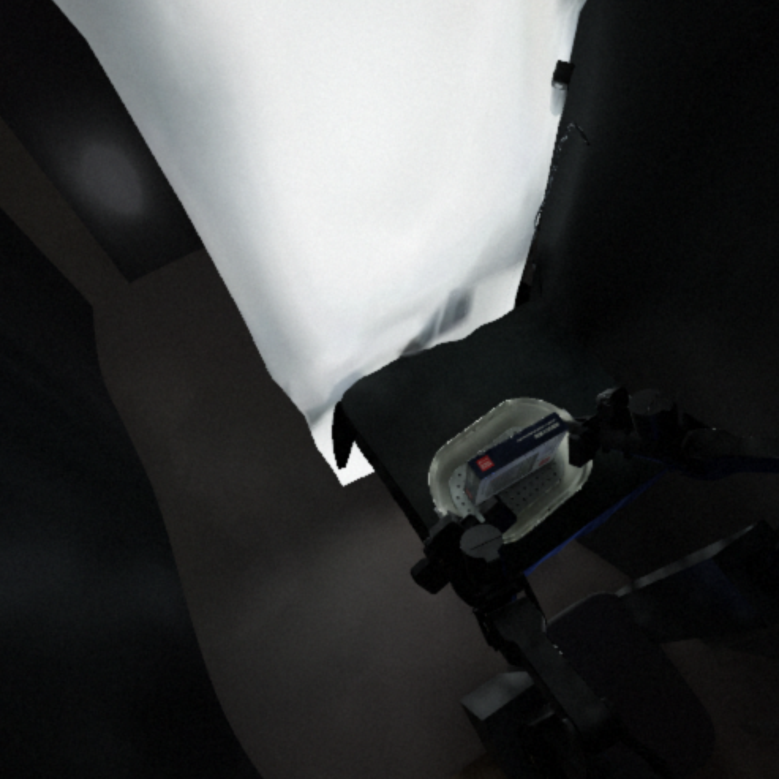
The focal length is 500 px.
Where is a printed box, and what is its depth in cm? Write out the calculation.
Pixel: (528, 449)
Edges: (463, 488), (567, 426)
Span in the image = √((567 - 463)² + (488 - 426)²) = 121 px
Physical span ≈ 21.1 cm
Distance = focal length × physical span / span in the image = 500 × 21.1 / 121 = 87.2 cm
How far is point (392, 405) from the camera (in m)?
1.041
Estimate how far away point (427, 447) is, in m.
0.999
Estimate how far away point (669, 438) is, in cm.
76.8
